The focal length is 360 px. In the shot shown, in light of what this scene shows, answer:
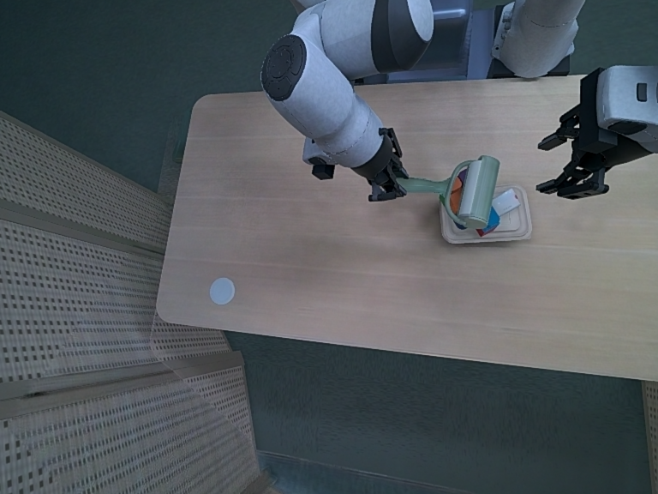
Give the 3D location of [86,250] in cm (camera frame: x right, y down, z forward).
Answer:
(-73.6, 0.9, 109.4)

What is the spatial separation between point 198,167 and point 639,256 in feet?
3.638

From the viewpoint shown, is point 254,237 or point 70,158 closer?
point 254,237

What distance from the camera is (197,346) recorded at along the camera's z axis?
1384 millimetres

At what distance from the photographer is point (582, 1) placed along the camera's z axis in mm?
711

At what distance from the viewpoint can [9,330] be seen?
2.504ft

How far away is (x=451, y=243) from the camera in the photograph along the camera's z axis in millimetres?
856

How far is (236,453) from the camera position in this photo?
4.454 feet

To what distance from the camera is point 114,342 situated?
1.011 m

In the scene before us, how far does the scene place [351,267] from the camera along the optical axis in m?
0.894

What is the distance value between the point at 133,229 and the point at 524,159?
4.448 feet

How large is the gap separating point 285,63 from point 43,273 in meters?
0.890

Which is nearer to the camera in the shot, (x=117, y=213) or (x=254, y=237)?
(x=254, y=237)

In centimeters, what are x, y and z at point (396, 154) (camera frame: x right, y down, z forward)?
(11.9, -16.3, 63.9)

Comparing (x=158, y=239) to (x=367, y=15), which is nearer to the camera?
(x=367, y=15)

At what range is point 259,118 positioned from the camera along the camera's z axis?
1044mm

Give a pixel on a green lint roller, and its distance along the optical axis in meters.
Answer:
(481, 189), 0.597 meters

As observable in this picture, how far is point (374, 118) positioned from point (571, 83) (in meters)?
0.687
